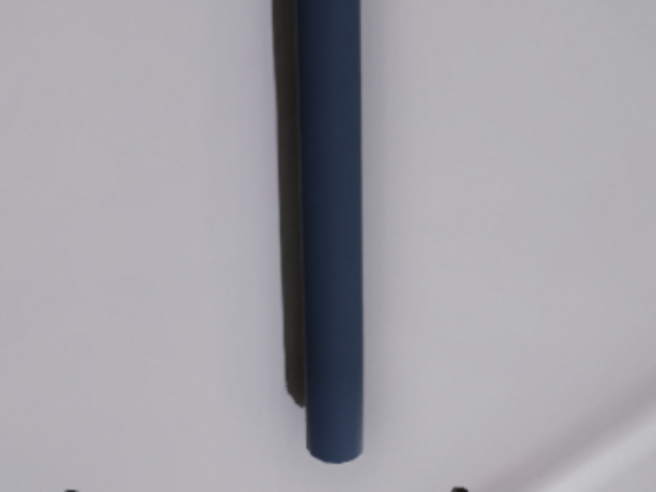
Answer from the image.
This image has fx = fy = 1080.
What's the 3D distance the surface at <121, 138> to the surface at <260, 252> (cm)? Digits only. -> 2.6
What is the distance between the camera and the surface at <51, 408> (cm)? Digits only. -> 16.4
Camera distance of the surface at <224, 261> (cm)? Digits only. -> 15.8
